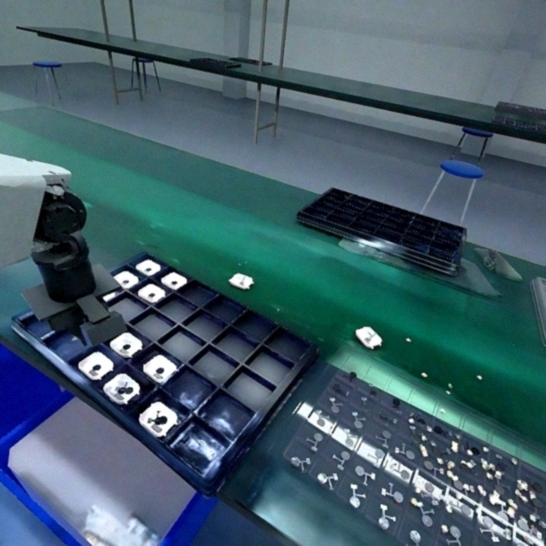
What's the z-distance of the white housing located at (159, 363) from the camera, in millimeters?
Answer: 590
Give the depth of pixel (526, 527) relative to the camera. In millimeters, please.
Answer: 458
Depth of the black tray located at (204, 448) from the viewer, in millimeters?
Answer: 486
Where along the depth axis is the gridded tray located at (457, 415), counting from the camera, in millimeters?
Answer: 584
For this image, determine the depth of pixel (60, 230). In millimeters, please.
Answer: 379
